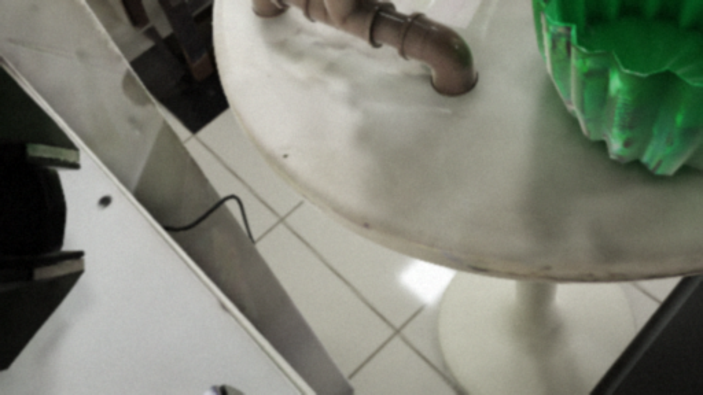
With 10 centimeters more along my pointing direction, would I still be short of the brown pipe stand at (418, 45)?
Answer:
Yes
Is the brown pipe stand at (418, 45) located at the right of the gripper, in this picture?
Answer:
Yes
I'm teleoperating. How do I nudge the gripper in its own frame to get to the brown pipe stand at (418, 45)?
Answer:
10.2 centimeters right, then 10.7 centimeters up, then 28.6 centimeters forward
